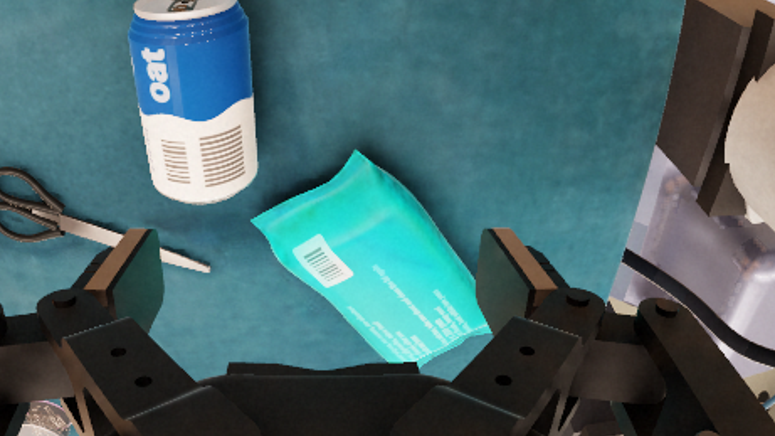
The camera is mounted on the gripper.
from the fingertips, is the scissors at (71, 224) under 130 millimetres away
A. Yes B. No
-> B
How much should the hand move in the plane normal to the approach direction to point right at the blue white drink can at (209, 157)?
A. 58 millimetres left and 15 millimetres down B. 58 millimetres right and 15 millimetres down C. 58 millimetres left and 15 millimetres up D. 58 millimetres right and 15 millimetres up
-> A
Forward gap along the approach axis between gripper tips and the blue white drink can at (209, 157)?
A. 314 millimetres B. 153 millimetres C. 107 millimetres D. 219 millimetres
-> B
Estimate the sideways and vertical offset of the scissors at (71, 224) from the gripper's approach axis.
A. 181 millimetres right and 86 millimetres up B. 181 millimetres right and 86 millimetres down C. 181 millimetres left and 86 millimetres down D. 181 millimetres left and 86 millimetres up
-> C
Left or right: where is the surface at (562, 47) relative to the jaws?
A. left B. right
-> B
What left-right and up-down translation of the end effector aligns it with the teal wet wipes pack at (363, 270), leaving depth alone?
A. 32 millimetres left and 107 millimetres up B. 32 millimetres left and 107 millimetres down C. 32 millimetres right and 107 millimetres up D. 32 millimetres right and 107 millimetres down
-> D
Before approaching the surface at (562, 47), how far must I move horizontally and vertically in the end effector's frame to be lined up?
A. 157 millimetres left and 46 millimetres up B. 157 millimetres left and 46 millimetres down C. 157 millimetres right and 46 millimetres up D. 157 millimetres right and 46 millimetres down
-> C
